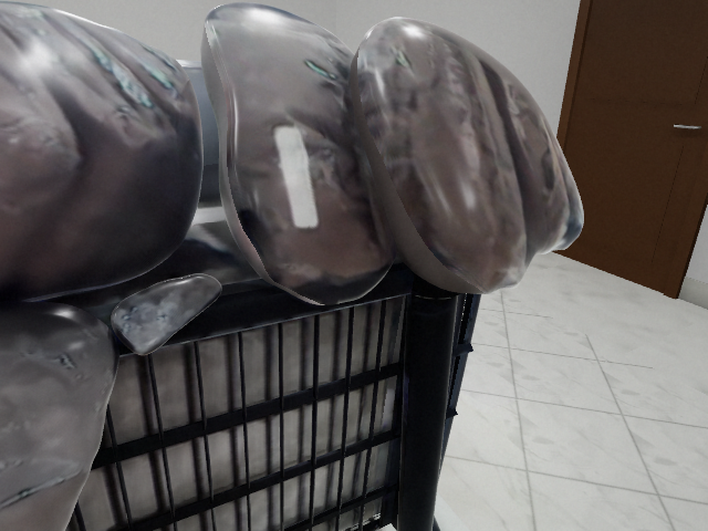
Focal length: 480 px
[request] is the brownish-grey packet at 330,236 thinner than 100 millimetres across
(yes/no)
[reply] Yes
[request] Which is nearer in depth, the brownish-grey packet at 330,236 or the black plastic crate at 423,446? Reply in plain English.
[reply] the brownish-grey packet
[request] Please estimate the real-world length of the brownish-grey packet at 330,236, taking its longest visible dimension. (in millimetres) Reply in plain English.
[reply] Around 140 millimetres, longest side.
